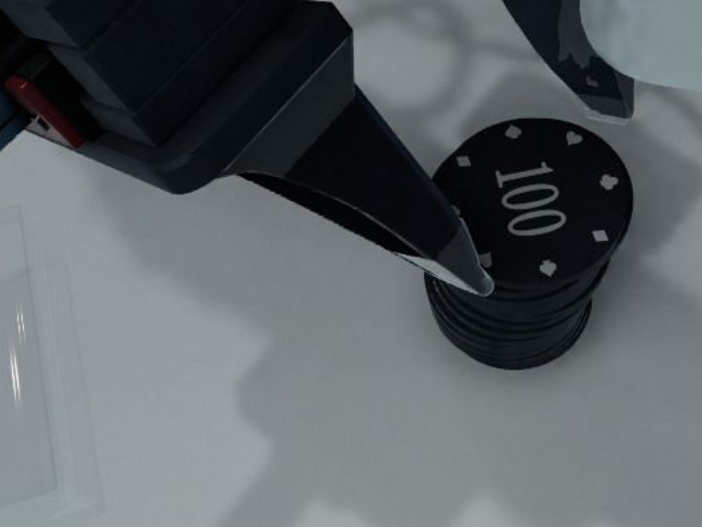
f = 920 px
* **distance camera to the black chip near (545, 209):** 183 mm
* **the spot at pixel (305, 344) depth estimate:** 235 mm
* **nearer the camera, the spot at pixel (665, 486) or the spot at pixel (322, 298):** The spot at pixel (665, 486)
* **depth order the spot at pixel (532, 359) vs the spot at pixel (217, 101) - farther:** The spot at pixel (532, 359)
